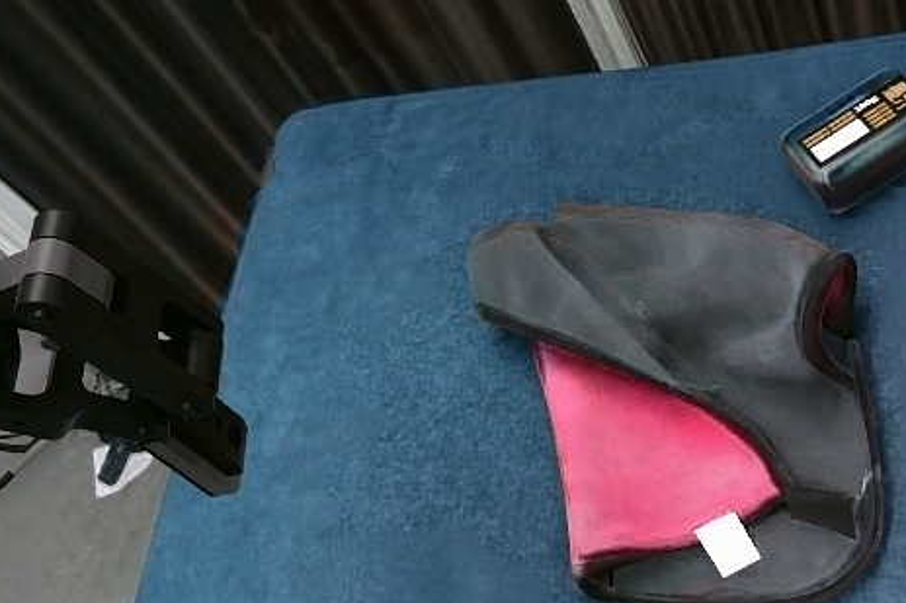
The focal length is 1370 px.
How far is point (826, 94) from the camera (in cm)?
78.0
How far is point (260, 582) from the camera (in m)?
0.79
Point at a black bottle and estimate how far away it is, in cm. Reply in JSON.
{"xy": [897, 120], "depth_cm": 71.1}
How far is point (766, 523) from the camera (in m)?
0.67
